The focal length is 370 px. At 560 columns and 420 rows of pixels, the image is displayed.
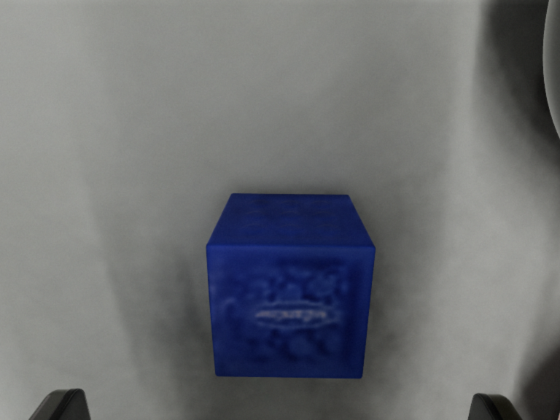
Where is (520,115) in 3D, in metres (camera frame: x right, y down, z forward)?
(0.102, -0.040, 0.154)

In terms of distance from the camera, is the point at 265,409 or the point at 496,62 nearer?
the point at 496,62

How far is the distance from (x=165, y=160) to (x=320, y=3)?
3.60 inches

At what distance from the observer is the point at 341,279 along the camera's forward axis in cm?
12.0

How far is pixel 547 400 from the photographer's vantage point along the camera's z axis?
8.18 inches

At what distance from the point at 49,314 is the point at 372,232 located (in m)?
0.17

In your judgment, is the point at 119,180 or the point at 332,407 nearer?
the point at 119,180

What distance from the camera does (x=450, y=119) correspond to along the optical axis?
155mm

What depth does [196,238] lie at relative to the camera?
0.18 metres

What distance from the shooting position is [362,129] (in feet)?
0.52

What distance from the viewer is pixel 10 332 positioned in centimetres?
19.9

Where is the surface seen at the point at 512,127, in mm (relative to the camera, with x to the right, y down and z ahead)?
(100, -36, 155)

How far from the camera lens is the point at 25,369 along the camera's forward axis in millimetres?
208

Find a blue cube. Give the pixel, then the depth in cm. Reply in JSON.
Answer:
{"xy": [261, 313], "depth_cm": 12.6}

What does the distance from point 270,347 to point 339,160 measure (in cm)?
8.3

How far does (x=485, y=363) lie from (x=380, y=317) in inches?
2.65

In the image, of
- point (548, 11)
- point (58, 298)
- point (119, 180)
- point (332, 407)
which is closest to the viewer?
point (548, 11)

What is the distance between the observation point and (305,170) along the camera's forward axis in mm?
164
